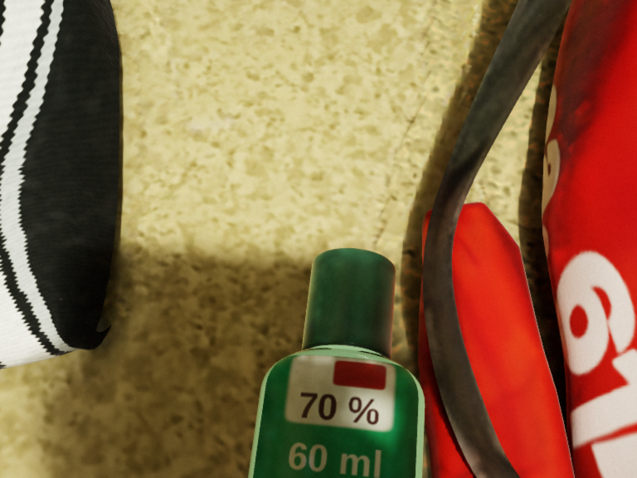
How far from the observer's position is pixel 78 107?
229 mm

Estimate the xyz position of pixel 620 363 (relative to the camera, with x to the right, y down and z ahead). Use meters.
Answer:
(0.084, 0.034, 0.183)

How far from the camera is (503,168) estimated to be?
0.246 meters

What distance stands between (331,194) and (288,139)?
2.8cm

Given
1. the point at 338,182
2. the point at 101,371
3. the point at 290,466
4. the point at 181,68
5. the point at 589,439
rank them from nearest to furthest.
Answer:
1. the point at 290,466
2. the point at 589,439
3. the point at 101,371
4. the point at 338,182
5. the point at 181,68

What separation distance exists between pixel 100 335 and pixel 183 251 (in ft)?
0.132

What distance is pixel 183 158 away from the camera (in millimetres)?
250

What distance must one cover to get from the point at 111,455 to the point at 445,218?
12.8 cm

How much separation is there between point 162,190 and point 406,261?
0.305 feet

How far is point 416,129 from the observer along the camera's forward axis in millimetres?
253

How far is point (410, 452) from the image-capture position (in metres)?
0.146

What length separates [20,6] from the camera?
0.242m

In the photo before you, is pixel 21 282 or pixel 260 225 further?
pixel 260 225

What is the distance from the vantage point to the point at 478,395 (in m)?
0.189

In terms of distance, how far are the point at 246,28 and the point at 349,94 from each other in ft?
0.174

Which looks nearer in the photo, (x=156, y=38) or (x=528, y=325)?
(x=528, y=325)

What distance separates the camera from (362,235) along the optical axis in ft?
0.776

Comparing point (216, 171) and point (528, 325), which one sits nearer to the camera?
point (528, 325)

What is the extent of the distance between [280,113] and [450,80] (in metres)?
0.068

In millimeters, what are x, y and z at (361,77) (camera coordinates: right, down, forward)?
(17, -64, 263)

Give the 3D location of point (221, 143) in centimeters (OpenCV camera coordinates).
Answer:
(-3.7, -3.6, 25.2)

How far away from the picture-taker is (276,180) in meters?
0.245

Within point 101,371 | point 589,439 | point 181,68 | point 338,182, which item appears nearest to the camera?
point 589,439
